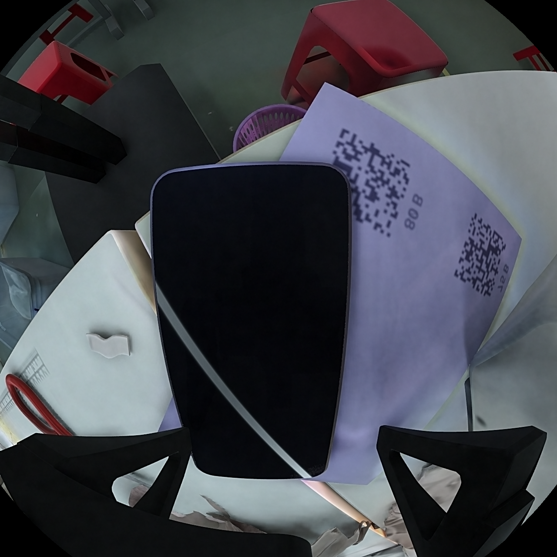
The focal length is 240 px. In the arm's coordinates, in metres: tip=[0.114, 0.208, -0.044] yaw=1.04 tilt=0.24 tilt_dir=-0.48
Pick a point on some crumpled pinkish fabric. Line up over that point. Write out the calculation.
Crumpled pinkish fabric: at (325, 544)
Where the gripper would land: (284, 437)
Gap right in the image ≈ 0.039 m
Gap up in the image ≈ -0.155 m
Image right, in the arm's axes = (cos(yaw), sin(yaw)) = (cos(1.04), sin(1.04)) = (0.506, 0.862)
Image up, in the arm's axes = (-sin(yaw), cos(yaw)) = (-0.862, 0.506)
Move = gap right × image right + gap up × image up = 0.039 × (0.506, 0.862) + (-0.155) × (-0.862, 0.506) = (0.153, -0.045) m
New position = tip + move = (0.114, 0.208) + (0.153, -0.045) = (0.267, 0.163) m
Length of the move = √(0.153² + (-0.045)²) = 0.159 m
Already lined up (within 0.02 m)? 0.159 ≥ 0.02, so no
